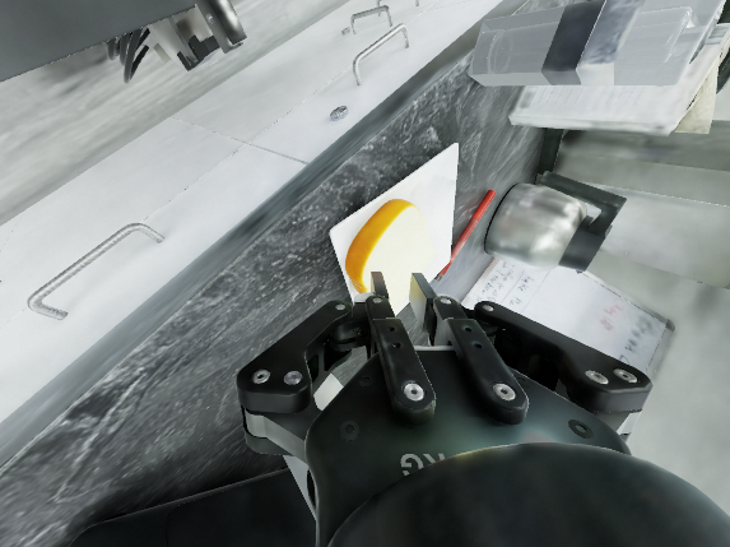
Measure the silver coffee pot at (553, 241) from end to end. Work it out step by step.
Actual span ~ 17.4 cm
Edges: (535, 272), (569, 178)
Apparent span = sqrt((569 - 535)**2 + (272 - 178)**2) = 100 px
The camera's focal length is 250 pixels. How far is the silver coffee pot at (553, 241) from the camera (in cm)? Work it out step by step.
Depth = focal length * actual span / apparent span = 250 * 17.4 / 100 = 43.5 cm
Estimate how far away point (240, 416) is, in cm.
24.1
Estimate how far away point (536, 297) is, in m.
0.570
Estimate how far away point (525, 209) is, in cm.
45.2
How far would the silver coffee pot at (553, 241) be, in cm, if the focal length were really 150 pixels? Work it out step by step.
Depth = focal length * actual span / apparent span = 150 * 17.4 / 100 = 26.1 cm
